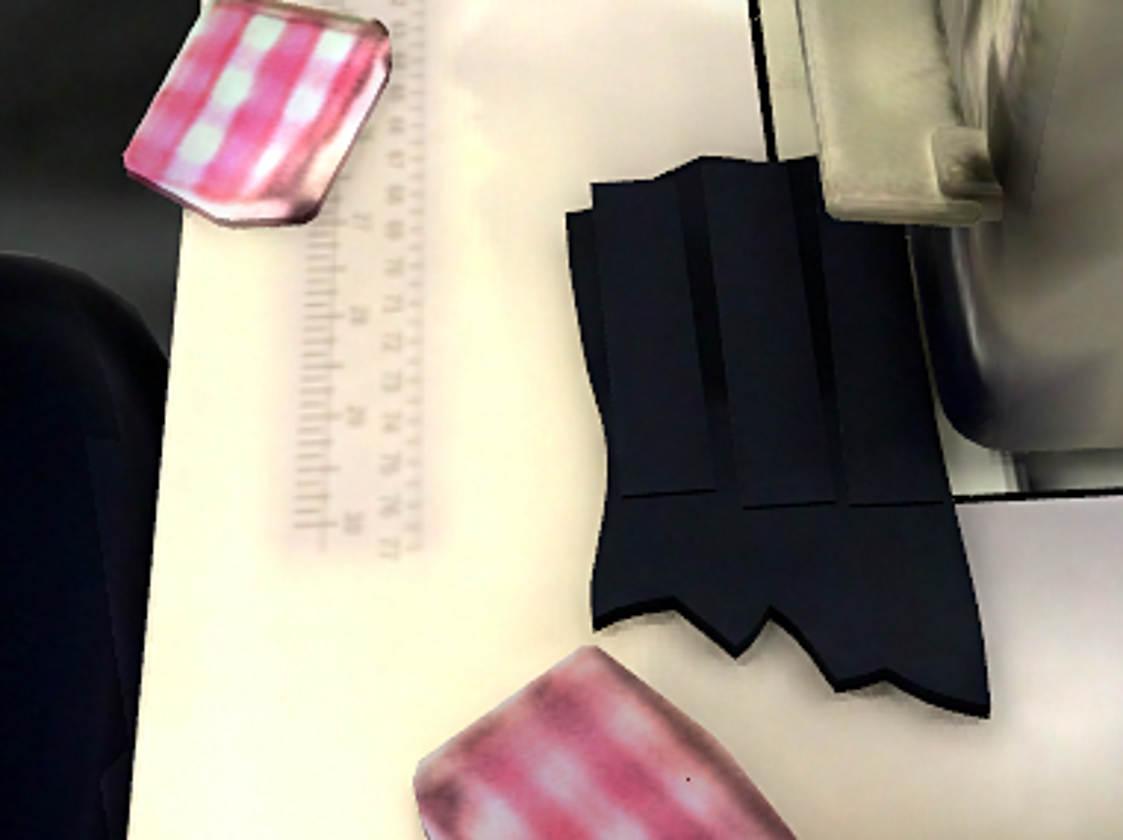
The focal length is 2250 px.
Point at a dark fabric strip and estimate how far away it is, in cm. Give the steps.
Pixel: (756, 296)
Edge pixels: (722, 339), (810, 329)
Apparent span = sqrt((810 - 722)^2 + (339 - 329)^2) = 89 px
True span: about 1.7 cm
Depth = focal length * true span / apparent span = 2250 * 1.7 / 89 = 43.0 cm
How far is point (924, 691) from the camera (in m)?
0.386
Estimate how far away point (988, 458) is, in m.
0.421
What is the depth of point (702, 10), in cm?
49.1
